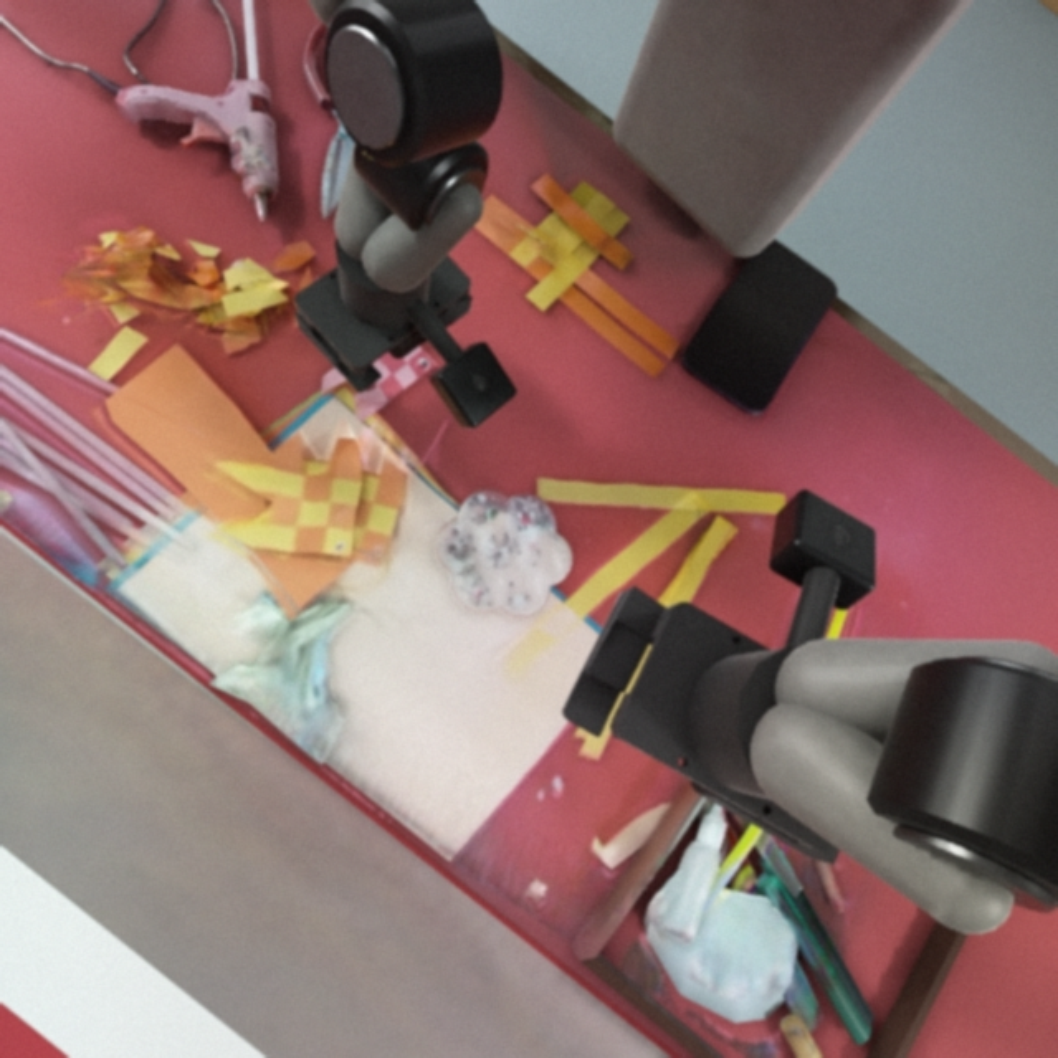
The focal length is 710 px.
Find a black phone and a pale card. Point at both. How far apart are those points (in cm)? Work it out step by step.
Black phone: pixel (718, 356), depth ~ 61.4 cm
Pale card: pixel (442, 741), depth ~ 50.6 cm
Difference in the image plane ~ 37.4 cm
Depth difference = 61.4 - 50.6 = 10.8 cm
Total distance = sqrt(difference in the image plane**2 + depth difference**2) = sqrt(37.4**2 + 10.8**2) = 38.9 cm
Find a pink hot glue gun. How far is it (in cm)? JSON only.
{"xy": [237, 126], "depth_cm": 56.4}
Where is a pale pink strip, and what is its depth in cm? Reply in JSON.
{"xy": [83, 448], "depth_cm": 50.9}
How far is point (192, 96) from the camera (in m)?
0.56
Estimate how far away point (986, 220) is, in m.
1.70
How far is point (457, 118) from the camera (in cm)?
31.9
